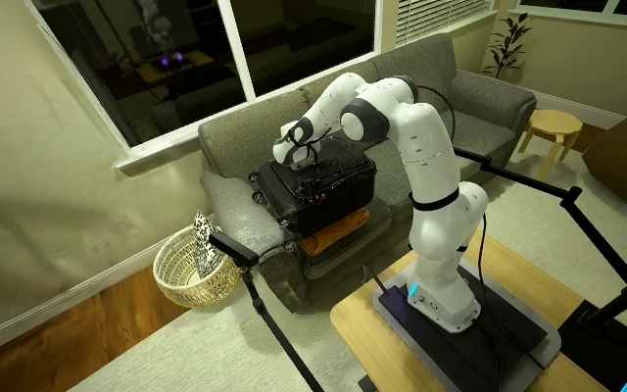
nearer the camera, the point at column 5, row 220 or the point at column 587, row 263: point at column 5, row 220
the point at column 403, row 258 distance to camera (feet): 4
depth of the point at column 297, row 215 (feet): 4
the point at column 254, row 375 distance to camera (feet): 5
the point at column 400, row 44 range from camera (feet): 8
